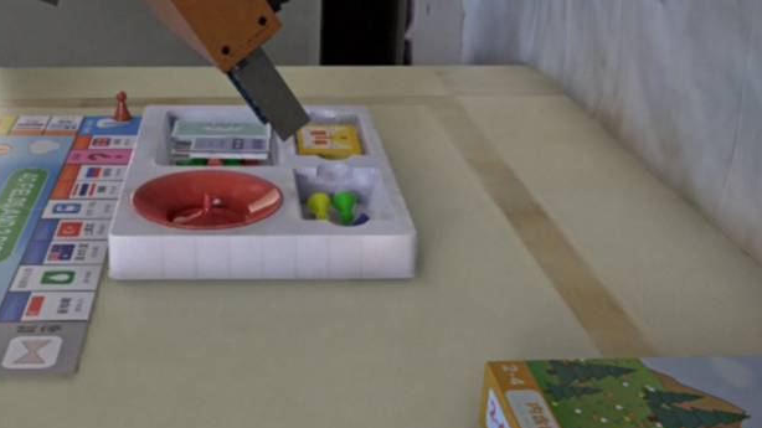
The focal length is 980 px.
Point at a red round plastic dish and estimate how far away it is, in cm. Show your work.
Location: (171, 201)
Edge pixels: (130, 199), (282, 199)
Apparent span = 282 − 130 = 152 px
True span ≈ 10.1 cm
Depth = focal length × true span ÷ apparent span = 980 × 10.1 ÷ 152 = 65.1 cm
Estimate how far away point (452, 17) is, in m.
1.493
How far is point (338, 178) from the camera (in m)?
0.727
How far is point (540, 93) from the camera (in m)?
1.009
